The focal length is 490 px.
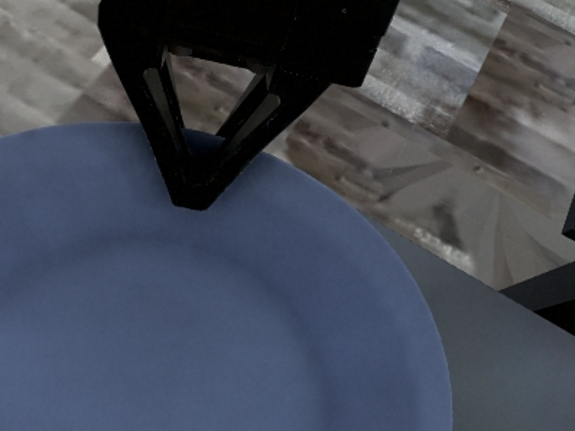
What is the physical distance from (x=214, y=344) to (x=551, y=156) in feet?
4.734

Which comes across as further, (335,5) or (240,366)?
(240,366)

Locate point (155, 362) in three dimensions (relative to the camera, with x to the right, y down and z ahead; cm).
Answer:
(-5.8, 6.4, 21.0)

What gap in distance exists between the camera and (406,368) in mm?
205

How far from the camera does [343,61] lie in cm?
10.8

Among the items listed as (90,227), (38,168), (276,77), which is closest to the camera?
(276,77)

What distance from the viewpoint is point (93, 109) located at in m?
1.217

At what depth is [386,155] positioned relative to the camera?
4.338 ft

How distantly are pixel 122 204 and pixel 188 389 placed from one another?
0.091 m

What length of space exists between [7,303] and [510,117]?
1.494m

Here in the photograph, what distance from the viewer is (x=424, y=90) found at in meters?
1.428

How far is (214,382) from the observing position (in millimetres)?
217

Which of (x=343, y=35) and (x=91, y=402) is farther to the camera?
(x=91, y=402)

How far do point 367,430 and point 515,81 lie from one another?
1.513m

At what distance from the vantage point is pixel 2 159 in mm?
157

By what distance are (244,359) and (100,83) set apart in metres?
1.209

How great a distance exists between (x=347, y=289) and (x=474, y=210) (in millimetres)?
1200

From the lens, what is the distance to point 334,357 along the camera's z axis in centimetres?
21.9

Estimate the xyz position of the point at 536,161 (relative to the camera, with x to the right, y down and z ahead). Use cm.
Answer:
(68.7, -15.1, 140.2)

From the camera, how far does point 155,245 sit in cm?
19.9

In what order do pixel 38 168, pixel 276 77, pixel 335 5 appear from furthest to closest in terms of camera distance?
pixel 38 168 > pixel 276 77 > pixel 335 5

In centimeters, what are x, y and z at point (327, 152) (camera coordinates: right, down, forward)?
(10.2, -16.7, 129.3)

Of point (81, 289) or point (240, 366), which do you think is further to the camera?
point (240, 366)
